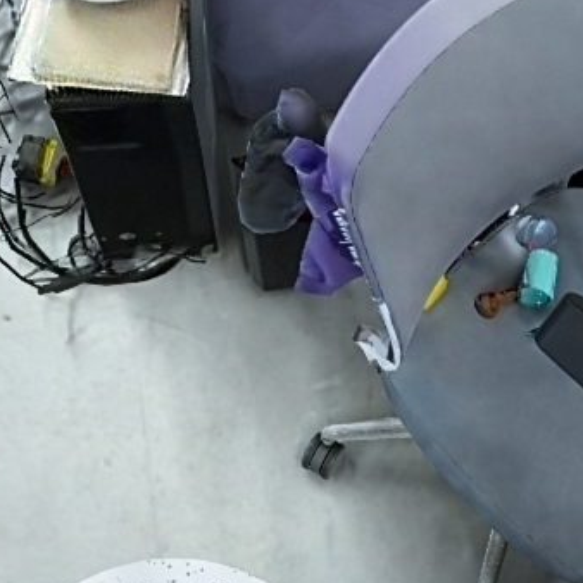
Query: How far is it from the teal cup seen at column 537, row 283 over to the chair seen at column 442, row 176? Answer in a sentence.
Result: The distance is about 0.31 m.
Query: Camera distance of the teal cup seen at column 537, row 283? Answer in a sentence.
Result: The depth is 1.50 m.
Query: Seen from the camera, which is farther off, the chair seen at column 442, row 176 or pixel column 219, row 332? Answer in a sentence.
Result: I'd go with pixel column 219, row 332.
Query: is pixel column 404, row 261 behind pixel column 459, row 292 depth-wise
Result: no
